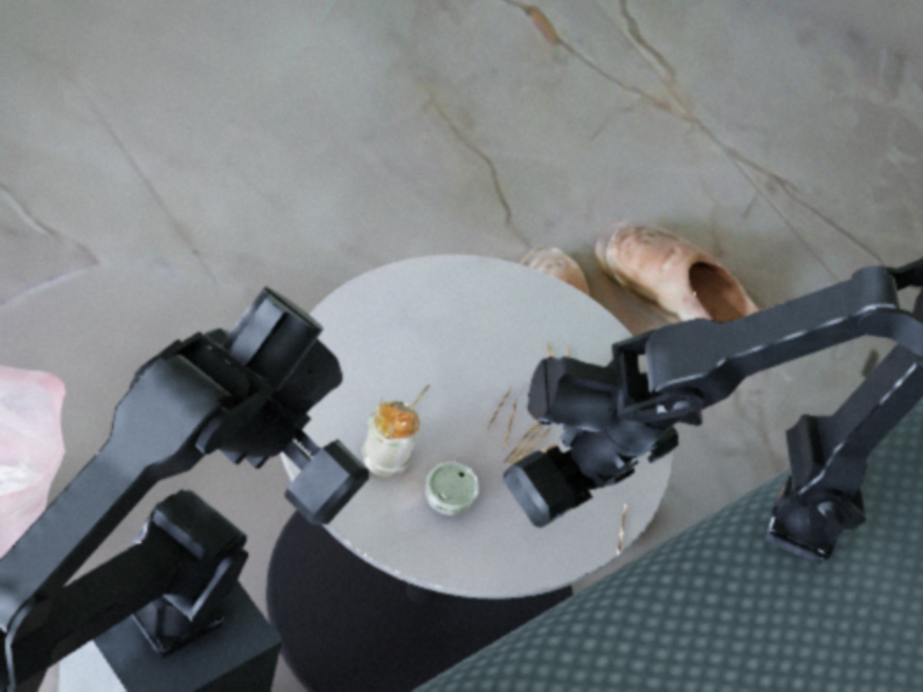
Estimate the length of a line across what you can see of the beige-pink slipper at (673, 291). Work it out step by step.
Actual size ≈ 10.2 cm
Edge pixels: (659, 314), (699, 249)
Apparent size = √((699 − 659)² + (314 − 249)²) = 76 px
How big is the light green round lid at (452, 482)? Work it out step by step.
Actual size ≈ 5.4 cm
Edge pixels: (452, 461), (452, 515)
Apparent size = 515 − 461 = 54 px
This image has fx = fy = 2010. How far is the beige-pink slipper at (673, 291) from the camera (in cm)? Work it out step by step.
Distance from the camera = focal length × actual size ÷ apparent size = 2010 × 10.2 ÷ 76 = 269.8 cm
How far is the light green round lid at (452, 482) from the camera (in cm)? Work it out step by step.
Distance from the camera = focal length × actual size ÷ apparent size = 2010 × 5.4 ÷ 54 = 201.0 cm
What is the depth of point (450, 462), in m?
1.951
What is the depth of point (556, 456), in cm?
185.8
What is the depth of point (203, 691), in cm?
178.7
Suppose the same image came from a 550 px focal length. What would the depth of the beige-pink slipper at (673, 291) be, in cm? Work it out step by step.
Distance from the camera = focal length × actual size ÷ apparent size = 550 × 10.2 ÷ 76 = 73.8 cm
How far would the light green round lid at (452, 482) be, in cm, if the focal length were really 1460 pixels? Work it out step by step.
Distance from the camera = focal length × actual size ÷ apparent size = 1460 × 5.4 ÷ 54 = 146.0 cm
